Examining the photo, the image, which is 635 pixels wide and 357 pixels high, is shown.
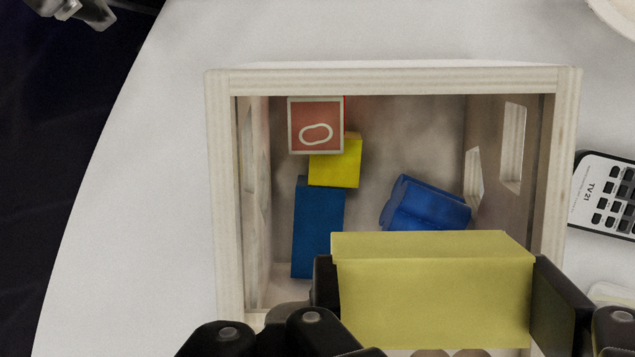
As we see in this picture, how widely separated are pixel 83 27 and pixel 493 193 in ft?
3.33

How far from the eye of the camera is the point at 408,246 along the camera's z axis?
0.17 m

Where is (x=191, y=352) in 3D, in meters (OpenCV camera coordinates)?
(-0.026, 0.035, 0.107)

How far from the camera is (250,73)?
19.4 cm

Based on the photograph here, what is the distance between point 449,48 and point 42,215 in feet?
3.55

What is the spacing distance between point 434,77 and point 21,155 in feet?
3.76

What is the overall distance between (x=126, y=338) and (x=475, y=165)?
27.0 cm

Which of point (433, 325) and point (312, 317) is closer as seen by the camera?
point (312, 317)

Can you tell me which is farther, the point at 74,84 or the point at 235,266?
the point at 74,84

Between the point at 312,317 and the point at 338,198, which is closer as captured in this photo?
the point at 312,317

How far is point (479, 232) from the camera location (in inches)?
7.04

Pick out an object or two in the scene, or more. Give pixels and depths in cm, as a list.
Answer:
- yellow block [376,281]: 15.5 cm

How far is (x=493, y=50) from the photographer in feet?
1.07

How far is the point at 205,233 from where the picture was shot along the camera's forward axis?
359 mm

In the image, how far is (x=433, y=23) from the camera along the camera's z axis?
1.064 feet

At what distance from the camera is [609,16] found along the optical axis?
0.865 ft

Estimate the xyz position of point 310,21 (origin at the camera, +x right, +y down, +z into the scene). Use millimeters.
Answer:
(-4, -97, 325)

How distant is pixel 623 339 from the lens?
0.11m
